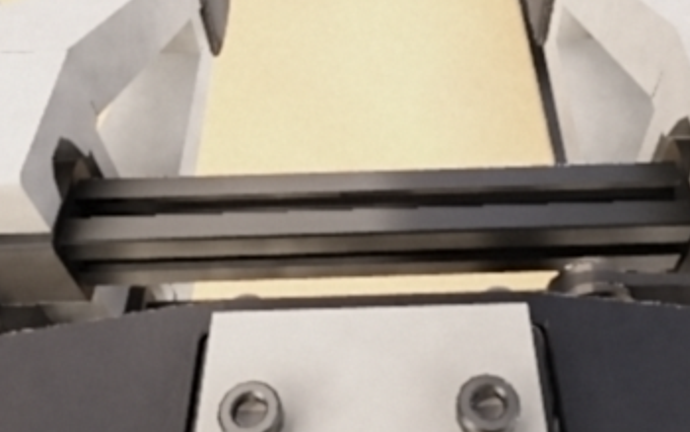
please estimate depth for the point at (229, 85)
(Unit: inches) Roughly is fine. 11 inches
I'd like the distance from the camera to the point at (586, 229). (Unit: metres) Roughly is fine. 0.08 metres
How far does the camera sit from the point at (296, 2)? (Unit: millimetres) 263 millimetres
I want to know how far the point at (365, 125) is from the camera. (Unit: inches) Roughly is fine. 11 inches
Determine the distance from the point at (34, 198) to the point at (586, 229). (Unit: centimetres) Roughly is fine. 6 centimetres
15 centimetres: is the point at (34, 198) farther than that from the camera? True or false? false
